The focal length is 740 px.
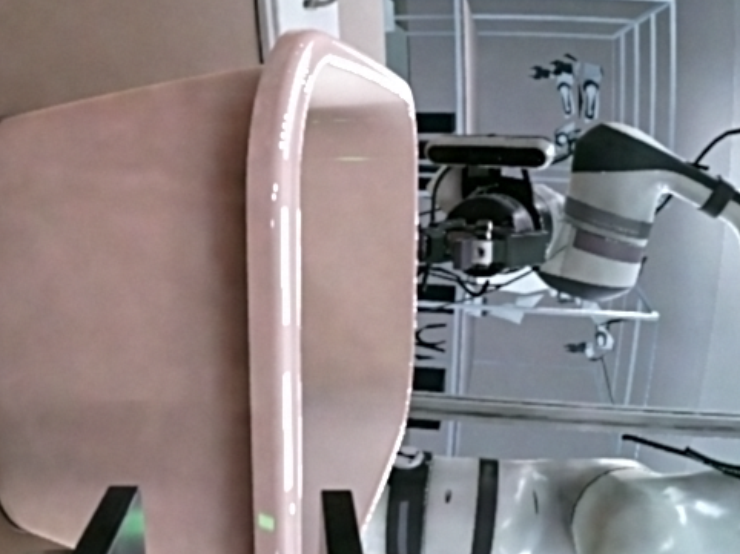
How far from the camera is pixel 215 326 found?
0.226 metres

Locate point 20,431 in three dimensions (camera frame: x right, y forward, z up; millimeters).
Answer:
(-135, 259, -60)

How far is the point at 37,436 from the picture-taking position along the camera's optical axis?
25.7cm

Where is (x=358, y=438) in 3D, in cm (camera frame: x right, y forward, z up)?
(-0.6, 46.5, -10.3)

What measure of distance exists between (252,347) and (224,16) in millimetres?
389

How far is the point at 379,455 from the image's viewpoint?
44.3cm

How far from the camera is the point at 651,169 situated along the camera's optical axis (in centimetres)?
70.0

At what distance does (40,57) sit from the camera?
0.302 metres

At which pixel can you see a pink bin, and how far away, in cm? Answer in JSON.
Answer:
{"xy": [142, 226], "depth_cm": 22.8}

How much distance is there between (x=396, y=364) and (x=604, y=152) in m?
0.339

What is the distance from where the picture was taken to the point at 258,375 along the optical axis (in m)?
0.207

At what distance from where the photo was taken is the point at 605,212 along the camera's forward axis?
0.715 m

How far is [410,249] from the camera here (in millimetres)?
508
